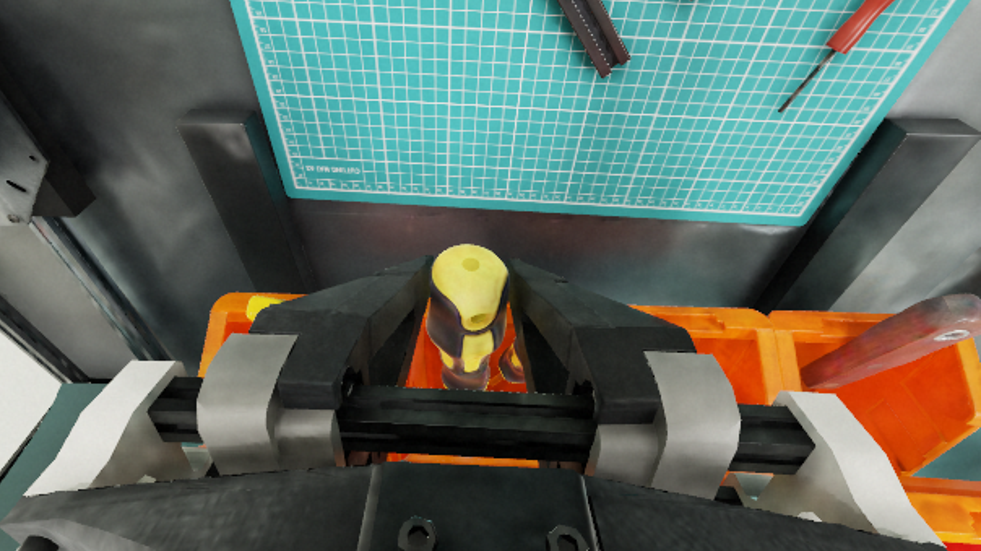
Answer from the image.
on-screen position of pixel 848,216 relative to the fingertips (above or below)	Above.
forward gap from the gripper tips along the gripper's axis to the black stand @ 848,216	18.5 centimeters.
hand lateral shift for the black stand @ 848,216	29.7 centimeters to the right.
